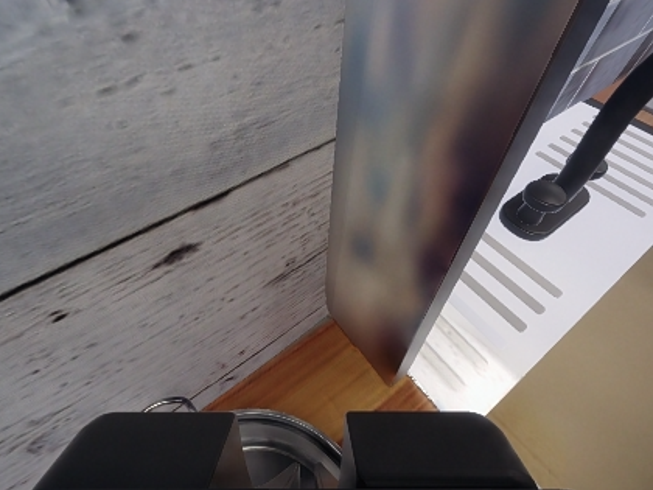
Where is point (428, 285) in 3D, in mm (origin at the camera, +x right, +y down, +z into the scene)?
(31, 12, 105)

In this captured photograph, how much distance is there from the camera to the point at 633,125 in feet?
1.043

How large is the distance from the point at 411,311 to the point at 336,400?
0.076m

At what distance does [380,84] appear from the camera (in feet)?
0.268

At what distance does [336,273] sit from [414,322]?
4.7 centimetres

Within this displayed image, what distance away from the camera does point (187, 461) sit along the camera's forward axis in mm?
38

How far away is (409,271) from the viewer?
109 millimetres

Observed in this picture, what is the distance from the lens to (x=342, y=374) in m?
0.177

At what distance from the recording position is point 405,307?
12.2 cm

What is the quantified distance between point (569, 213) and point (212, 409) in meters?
0.253

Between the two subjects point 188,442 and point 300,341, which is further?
point 300,341

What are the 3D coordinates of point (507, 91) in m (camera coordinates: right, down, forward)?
(0.031, -0.027, 0.060)

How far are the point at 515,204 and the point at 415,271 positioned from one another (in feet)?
0.569

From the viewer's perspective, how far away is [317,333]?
18.9 centimetres

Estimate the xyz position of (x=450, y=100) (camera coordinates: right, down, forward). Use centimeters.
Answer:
(2.5, -2.9, 7.0)

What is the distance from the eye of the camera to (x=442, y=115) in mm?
73

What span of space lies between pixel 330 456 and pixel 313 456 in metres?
0.021

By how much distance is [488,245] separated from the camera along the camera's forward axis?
9.05 inches

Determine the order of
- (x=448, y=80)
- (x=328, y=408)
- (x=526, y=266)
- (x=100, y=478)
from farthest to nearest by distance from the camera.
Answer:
(x=526, y=266) > (x=328, y=408) > (x=448, y=80) > (x=100, y=478)

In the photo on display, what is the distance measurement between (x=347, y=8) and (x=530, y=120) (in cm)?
4.7

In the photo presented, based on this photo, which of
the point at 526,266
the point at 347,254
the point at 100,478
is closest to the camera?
the point at 100,478

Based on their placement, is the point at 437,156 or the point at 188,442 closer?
the point at 188,442

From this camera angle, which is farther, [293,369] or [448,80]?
[293,369]
